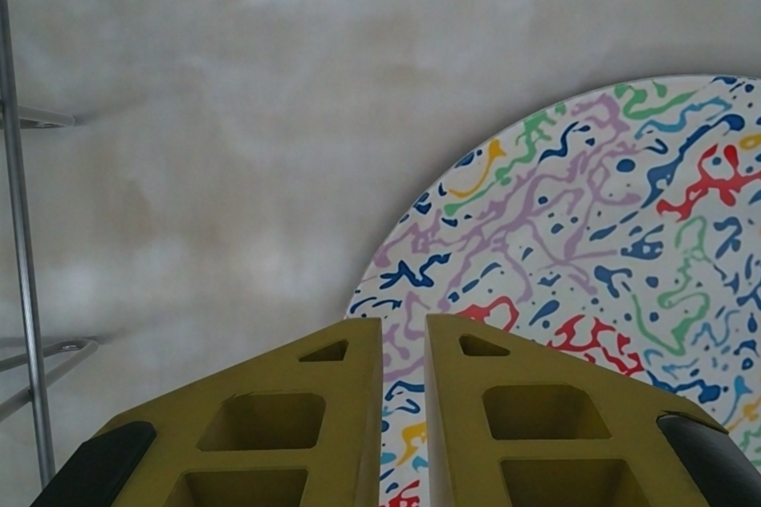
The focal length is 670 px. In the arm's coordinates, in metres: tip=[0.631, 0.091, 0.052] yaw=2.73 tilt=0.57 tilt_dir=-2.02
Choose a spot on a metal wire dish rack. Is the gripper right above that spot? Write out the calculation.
Metal wire dish rack: pixel (12, 111)
Going straight down, the gripper lands at: (399, 238)
Error right in the picture ≈ -0.094 m
Error up in the picture ≈ 0.036 m
Picture right, in the arm's axes = (cos(yaw), sin(yaw)) = (cos(2.73), sin(2.73)) = (-0.916, 0.400)
Picture up, in the arm's axes = (-sin(yaw), cos(yaw)) = (-0.400, -0.916)
Move = error right * picture right + error up * picture up = -0.094 * (-0.916, 0.400) + 0.036 * (-0.400, -0.916) = (0.072, -0.071) m
New position = tip + move = (0.631, 0.091) + (0.072, -0.071) = (0.703, 0.020) m
Length of the move = sqrt(0.072^2 + (-0.071)^2) = 0.101 m
Lined up (within 0.02 m)? 0.101 >= 0.02, so no
